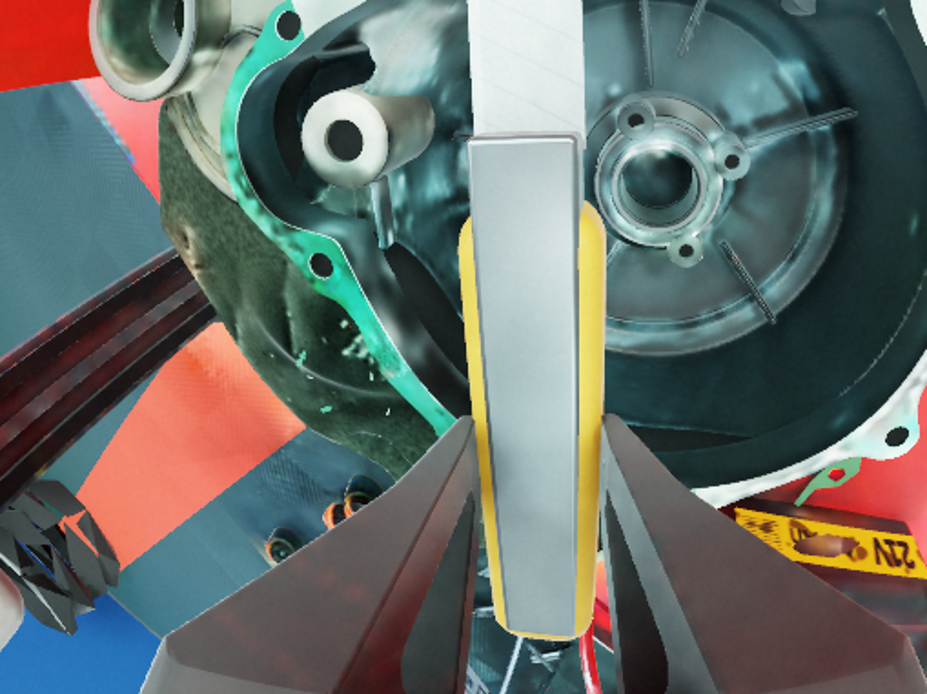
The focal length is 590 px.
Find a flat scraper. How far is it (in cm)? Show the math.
Position in the image: (521, 414)
Endpoints: (469, 213), (599, 213)
Size in pixels = 599 - 469 = 130 px
Real size ≈ 2.2 cm
Depth = focal length * real size / size in pixels = 590 * 2.2 / 130 = 10.0 cm
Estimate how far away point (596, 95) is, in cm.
17.1
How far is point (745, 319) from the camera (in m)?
0.18
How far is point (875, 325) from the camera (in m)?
0.14
